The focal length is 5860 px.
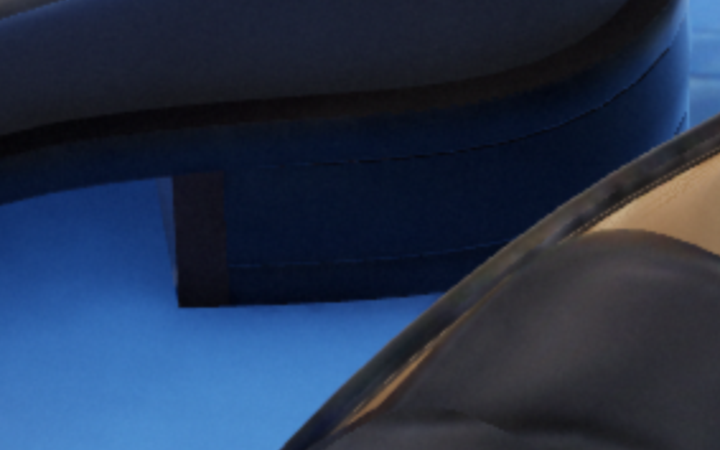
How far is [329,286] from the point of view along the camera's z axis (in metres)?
0.662

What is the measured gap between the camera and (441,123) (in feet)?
2.136

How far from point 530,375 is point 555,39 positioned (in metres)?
0.140

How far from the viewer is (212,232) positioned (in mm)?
658

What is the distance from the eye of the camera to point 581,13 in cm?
65.7

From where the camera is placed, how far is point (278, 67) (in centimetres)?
65.0

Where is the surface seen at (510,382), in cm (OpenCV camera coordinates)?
(1.3, 1.4, 52.3)

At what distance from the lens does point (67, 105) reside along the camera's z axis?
2.144 ft

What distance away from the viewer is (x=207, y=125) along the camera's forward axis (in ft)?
2.134

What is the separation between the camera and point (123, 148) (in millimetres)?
651

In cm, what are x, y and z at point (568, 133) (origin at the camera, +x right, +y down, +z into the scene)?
(2.3, -1.0, 65.8)

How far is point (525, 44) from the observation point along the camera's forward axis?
0.655 meters

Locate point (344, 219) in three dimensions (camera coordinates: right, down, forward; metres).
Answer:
(-0.002, -0.001, 0.656)
